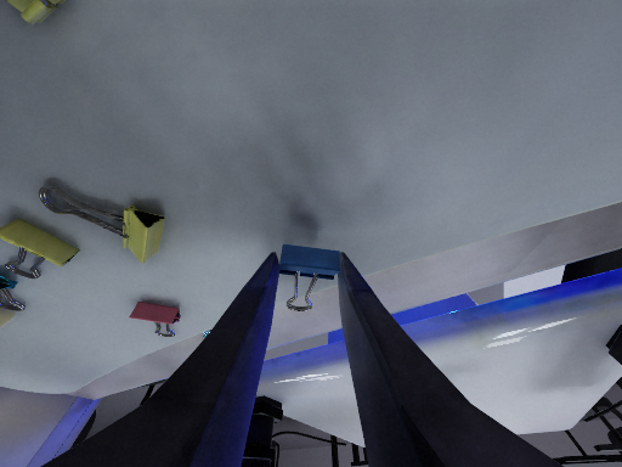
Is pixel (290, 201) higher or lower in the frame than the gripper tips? Higher.
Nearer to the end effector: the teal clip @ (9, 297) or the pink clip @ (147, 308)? The pink clip.
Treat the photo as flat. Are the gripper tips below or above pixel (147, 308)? Above.
